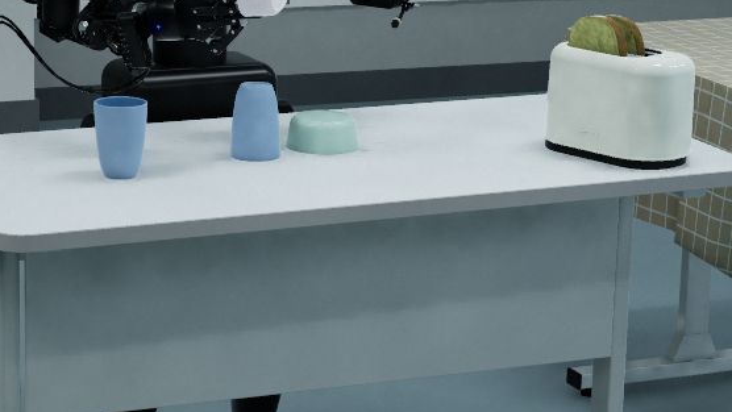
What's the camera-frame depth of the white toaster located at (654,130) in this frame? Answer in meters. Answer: That's 3.56 metres.
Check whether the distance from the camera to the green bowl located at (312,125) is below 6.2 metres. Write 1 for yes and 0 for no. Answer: 1
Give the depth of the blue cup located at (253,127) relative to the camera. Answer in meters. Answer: I'd say 3.55 metres.
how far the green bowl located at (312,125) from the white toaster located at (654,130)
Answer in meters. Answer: That's roughly 0.51 metres.
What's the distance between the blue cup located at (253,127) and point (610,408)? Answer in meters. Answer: My estimate is 0.80 metres.
